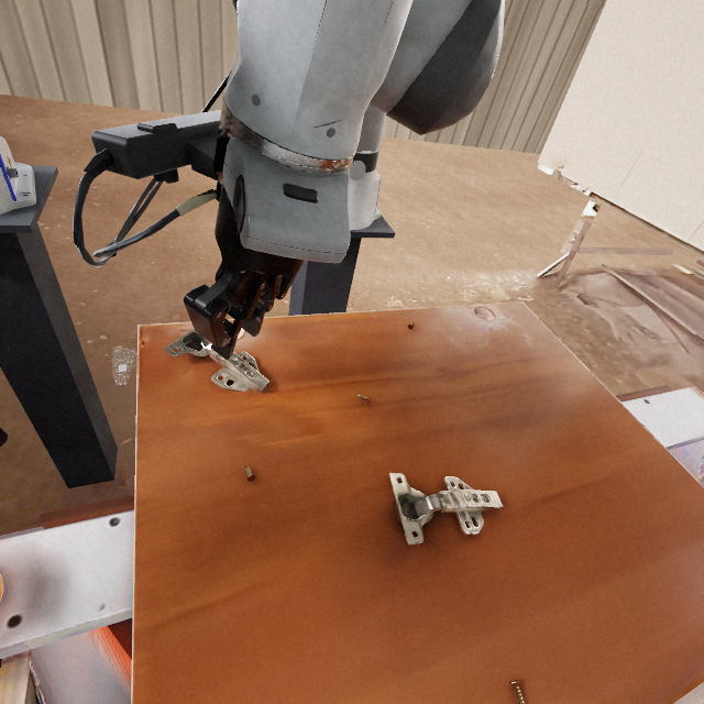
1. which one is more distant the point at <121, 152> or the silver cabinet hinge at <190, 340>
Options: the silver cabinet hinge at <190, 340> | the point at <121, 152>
the silver cabinet hinge at <190, 340>
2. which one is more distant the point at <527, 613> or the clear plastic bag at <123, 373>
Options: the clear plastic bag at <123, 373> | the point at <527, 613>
the clear plastic bag at <123, 373>
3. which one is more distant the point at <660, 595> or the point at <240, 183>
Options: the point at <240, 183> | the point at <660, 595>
the point at <660, 595>
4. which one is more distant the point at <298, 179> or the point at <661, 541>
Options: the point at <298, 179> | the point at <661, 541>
the point at <661, 541>
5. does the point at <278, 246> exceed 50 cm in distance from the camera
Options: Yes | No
No
